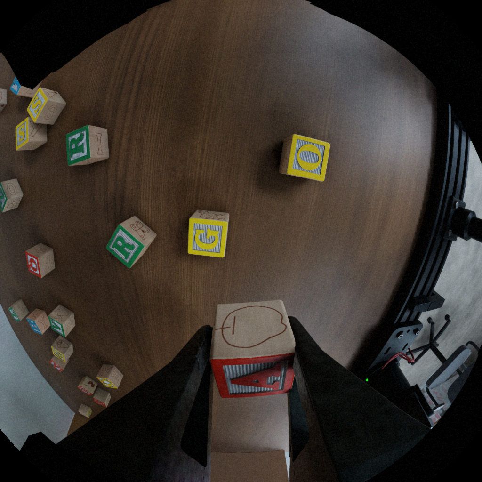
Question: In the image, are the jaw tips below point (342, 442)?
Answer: No.

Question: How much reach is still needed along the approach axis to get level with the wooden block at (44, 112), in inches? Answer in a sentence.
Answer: The approach-axis offset between the TCP and the wooden block at (44, 112) is 3.5 inches.

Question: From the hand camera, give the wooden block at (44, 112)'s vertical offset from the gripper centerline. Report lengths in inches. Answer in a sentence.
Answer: Measured in the wrist cam image, the wooden block at (44, 112)'s vertical distance from the end effector's aim line is 6.0 inches up.

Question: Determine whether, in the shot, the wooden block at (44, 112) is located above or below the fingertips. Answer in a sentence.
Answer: The wooden block at (44, 112) appears above the fingertips in the shot.

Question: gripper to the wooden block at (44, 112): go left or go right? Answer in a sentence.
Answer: The side of the gripper that the wooden block at (44, 112) is on is the left.

